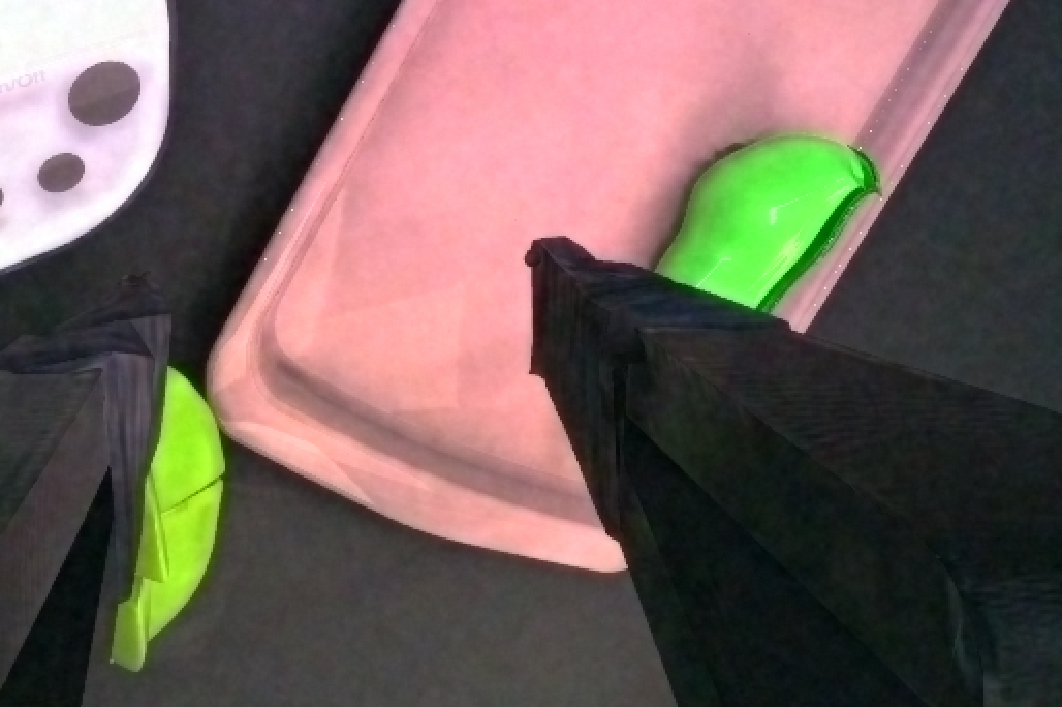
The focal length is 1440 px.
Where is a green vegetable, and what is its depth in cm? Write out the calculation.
Pixel: (755, 205)
Endpoints: (708, 169), (801, 255)
Span in pixels = √((801 - 708)² + (255 - 169)²) = 127 px
True span ≈ 2.9 cm
Depth = focal length × true span / span in pixels = 1440 × 2.9 / 127 = 32.9 cm
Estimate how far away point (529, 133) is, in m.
0.32
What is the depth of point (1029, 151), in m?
0.40
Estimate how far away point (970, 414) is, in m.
0.10
